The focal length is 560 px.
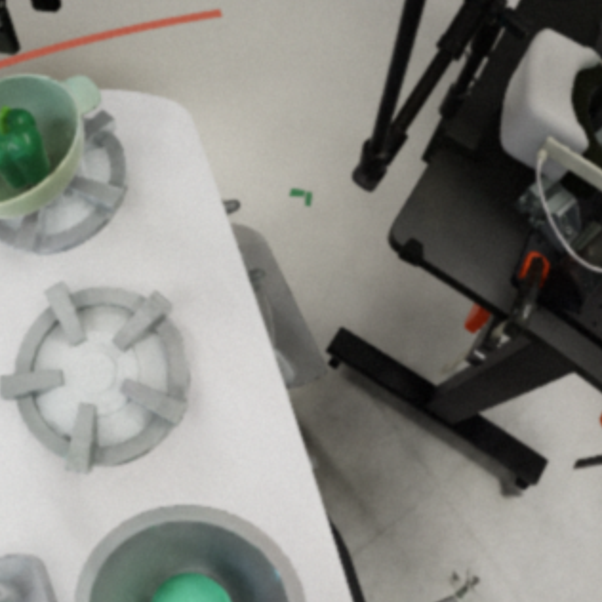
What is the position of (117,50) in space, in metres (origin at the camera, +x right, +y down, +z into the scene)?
(-0.554, -0.808, 1.587)

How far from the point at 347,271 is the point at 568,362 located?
0.85 meters

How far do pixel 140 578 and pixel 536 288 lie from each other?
0.46 m

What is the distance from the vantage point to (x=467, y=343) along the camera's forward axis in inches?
54.04

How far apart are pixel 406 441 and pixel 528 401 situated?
351mm

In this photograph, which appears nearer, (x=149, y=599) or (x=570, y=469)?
(x=149, y=599)

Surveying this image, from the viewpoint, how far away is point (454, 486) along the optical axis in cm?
124.9

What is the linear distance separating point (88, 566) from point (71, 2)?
1923 mm

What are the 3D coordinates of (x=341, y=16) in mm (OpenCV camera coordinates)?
(161, -958, 1724)

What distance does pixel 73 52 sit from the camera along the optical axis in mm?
1574

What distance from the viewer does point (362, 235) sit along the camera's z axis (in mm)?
1440

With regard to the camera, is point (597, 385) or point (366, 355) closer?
point (597, 385)

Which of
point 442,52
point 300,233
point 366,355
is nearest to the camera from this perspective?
point 442,52

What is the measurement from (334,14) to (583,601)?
6.228ft

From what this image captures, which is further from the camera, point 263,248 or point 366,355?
point 366,355

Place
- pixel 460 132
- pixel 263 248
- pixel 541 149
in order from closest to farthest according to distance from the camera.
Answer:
pixel 541 149 → pixel 460 132 → pixel 263 248

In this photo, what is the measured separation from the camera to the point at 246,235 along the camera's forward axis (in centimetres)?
69.2

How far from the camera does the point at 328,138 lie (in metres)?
1.53

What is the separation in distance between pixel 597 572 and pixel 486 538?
36.2 cm

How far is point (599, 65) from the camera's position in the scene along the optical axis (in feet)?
1.91

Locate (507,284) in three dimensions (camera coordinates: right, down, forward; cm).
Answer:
(22.9, -2.1, 59.4)

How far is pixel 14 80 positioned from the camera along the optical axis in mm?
371

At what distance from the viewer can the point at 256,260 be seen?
26.85 inches
